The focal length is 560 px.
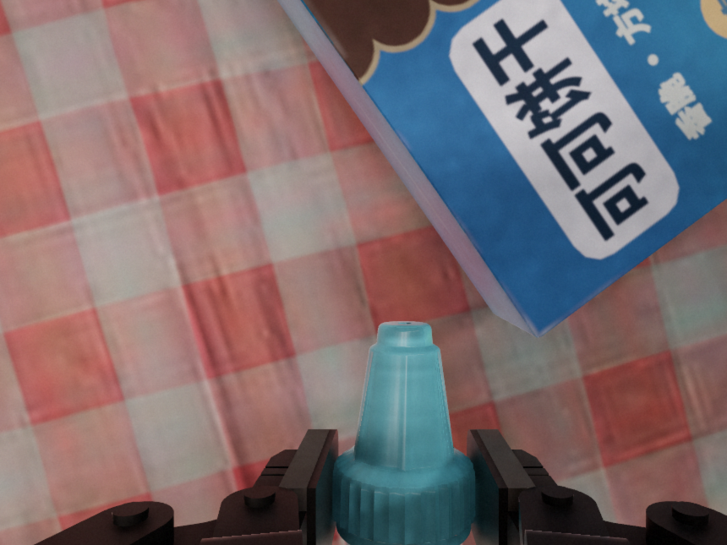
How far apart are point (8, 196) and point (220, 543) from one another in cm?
16.6

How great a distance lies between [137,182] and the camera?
0.19 metres

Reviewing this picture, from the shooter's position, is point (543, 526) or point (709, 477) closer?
point (543, 526)

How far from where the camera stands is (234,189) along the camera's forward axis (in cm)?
18.7

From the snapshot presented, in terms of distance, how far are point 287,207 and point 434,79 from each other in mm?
72

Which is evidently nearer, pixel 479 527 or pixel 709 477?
pixel 479 527

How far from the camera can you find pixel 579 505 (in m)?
0.09

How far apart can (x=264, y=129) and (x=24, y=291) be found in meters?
0.10

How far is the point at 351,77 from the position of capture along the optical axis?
14.2 cm

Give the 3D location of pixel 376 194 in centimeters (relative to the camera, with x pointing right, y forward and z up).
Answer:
(0.4, 18.7, 2.6)

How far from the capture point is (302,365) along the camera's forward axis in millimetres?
189

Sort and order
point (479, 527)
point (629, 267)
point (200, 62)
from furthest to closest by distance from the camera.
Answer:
point (200, 62), point (629, 267), point (479, 527)

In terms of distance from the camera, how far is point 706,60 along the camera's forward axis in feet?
0.44

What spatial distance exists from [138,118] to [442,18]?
0.353ft

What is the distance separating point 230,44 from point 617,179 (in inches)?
5.07

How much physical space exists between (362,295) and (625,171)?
3.52 inches

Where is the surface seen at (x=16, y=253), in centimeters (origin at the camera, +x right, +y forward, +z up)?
(-11.3, 18.9, 0.6)

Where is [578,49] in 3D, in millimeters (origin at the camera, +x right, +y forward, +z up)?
(53, 135, 55)

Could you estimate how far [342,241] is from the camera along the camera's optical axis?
0.614 ft

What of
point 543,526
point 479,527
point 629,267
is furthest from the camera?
point 629,267

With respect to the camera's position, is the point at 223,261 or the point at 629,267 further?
the point at 223,261

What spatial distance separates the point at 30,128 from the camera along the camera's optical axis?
7.41 inches

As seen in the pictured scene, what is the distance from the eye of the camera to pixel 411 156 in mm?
138
